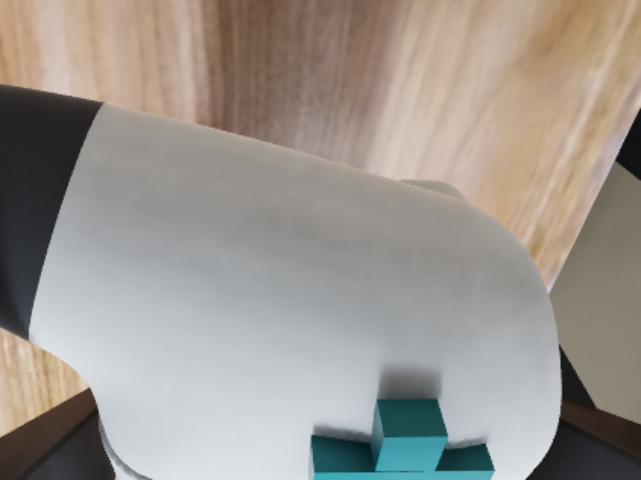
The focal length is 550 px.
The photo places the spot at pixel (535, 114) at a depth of 21.7 cm.
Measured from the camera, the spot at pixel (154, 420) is 6.4 cm away.
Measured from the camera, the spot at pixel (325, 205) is 6.3 cm away.
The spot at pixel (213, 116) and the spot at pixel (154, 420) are 16.6 cm apart.
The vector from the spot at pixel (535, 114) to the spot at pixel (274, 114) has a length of 9.9 cm.
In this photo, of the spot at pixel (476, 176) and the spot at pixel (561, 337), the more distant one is the spot at pixel (561, 337).
